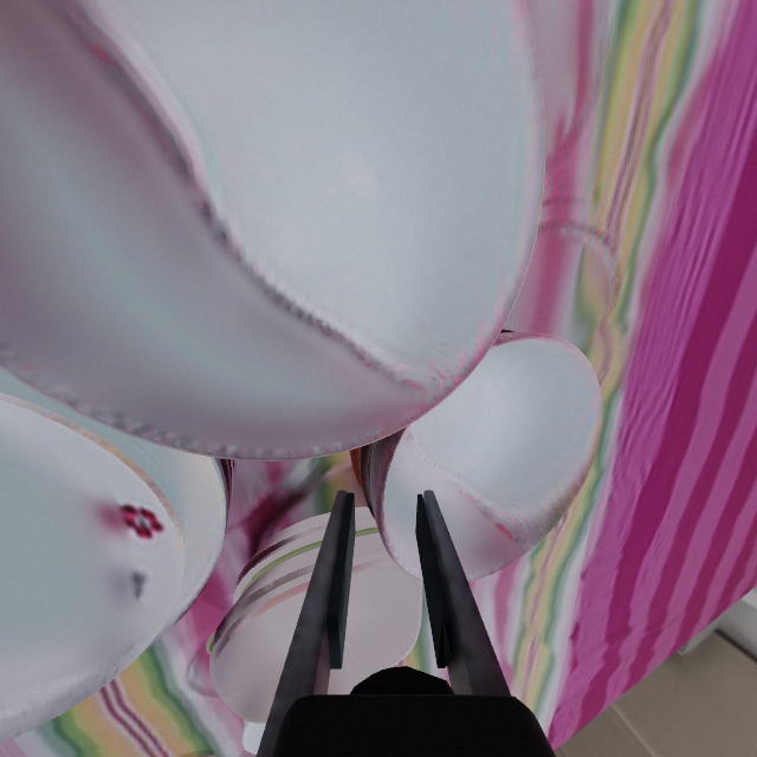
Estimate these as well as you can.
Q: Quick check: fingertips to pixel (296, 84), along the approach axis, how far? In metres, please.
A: 0.012 m.
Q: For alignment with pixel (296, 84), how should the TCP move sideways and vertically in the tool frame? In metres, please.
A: 0.028 m left, 0.148 m up.
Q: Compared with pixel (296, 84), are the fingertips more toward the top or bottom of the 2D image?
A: Bottom.
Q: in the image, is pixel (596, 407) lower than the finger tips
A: No.
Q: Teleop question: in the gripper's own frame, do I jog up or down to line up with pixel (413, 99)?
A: Up.
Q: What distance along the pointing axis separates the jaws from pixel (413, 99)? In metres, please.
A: 0.014 m.
